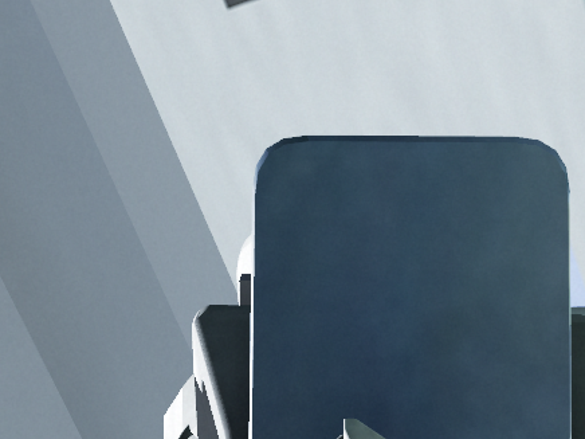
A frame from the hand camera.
[INFO] pixel (424, 219) distance from viewpoint: 9 inches
[INFO] depth at pixel (421, 275): 9 inches
[INFO] pixel (291, 245) ↔ pixel (580, 375) distance: 4 inches
